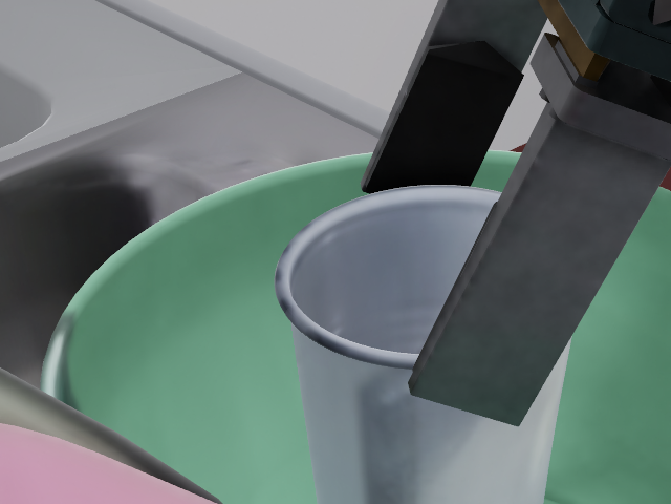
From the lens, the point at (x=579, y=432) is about 44.6 centimeters away.
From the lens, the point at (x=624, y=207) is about 29.9 centimeters away.
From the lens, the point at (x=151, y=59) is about 79.8 centimeters away.
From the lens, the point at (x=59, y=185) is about 70.3 centimeters away.
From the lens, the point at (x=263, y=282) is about 45.0 centimeters away.
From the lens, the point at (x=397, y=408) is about 33.7 centimeters away.
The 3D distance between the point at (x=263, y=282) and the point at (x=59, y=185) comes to 27.5 centimeters.
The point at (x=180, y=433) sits 42.3 centimeters from the camera.
